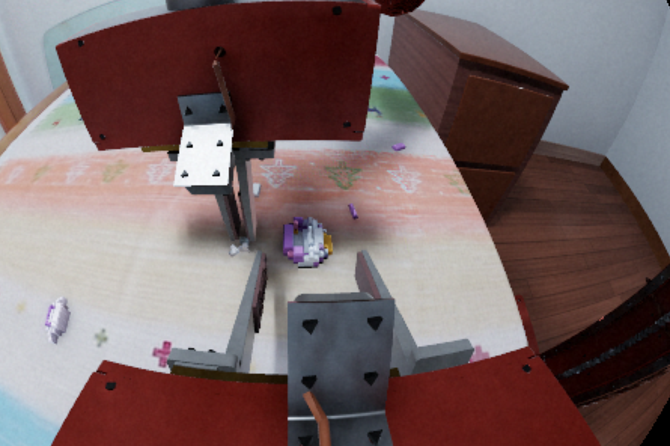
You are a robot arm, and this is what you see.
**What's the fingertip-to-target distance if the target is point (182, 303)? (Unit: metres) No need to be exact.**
roughly 0.11 metres

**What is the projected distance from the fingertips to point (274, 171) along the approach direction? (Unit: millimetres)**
roughly 141 millimetres

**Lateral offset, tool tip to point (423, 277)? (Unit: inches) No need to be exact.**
right 4 inches

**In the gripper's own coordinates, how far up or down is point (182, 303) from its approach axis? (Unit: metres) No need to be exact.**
down 0.04 metres

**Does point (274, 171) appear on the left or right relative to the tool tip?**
left

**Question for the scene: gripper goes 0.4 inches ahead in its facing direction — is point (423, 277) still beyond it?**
yes

